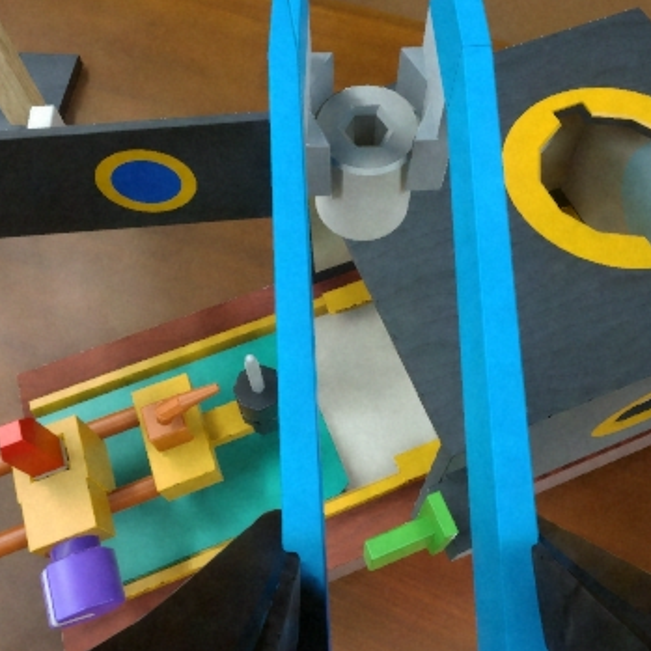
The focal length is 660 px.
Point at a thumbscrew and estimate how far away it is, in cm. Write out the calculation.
Position in the image: (79, 579)
Opposite edges: (70, 539), (90, 620)
Apparent size = √((90 - 70)² + (620 - 539)²) = 83 px
Physical size ≈ 2.9 cm
Distance from the camera = focal length · physical size / apparent size = 660 · 2.9 / 83 = 23.1 cm
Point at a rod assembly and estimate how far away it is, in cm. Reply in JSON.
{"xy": [90, 506], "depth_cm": 23.9}
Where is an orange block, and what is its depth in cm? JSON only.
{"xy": [170, 424], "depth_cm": 25.4}
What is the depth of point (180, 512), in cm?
28.9
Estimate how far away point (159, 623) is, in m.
0.04
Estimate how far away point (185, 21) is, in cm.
51.7
